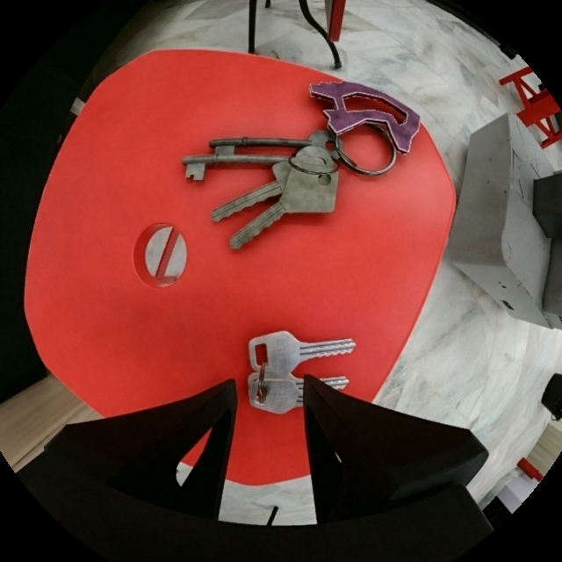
Query: What's the distance between the silver keys at (274, 400) and the surface at (192, 299)?
a: 0.098 metres
b: 0.064 metres
Result: b
Query: How far would I have to move to get from the surface at (327, 215) to the surface at (274, 62) in a straight line?
a: 0.104 metres
b: 0.062 metres
Result: a
Query: If I'm looking through this camera, how far away is the silver keys at (274, 400)?
a: 0.394 metres
b: 0.200 metres
c: 0.102 metres
d: 0.773 metres
Result: c
